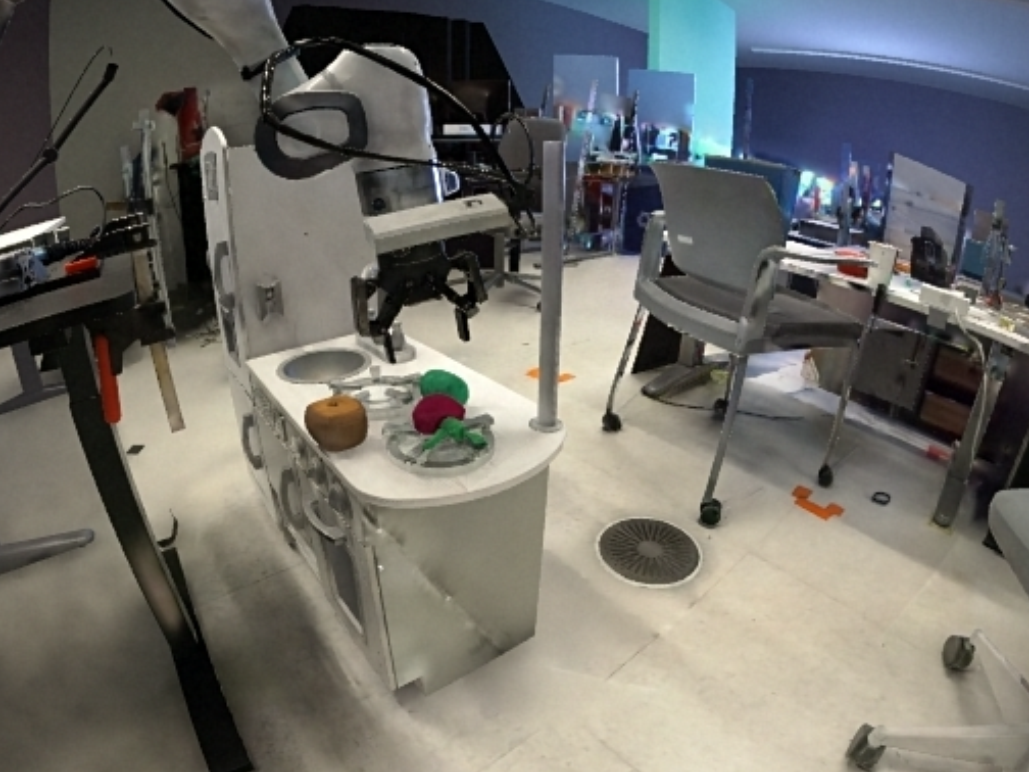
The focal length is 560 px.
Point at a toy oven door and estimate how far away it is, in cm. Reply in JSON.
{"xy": [348, 560], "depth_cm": 76.3}
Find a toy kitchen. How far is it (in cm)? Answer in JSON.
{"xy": [280, 454], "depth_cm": 90.2}
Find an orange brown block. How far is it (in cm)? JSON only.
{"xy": [331, 425], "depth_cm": 63.7}
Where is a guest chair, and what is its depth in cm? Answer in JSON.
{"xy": [748, 299], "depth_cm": 105.4}
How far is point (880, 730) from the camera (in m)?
0.62
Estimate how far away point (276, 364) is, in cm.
92.8
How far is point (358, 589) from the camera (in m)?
0.73
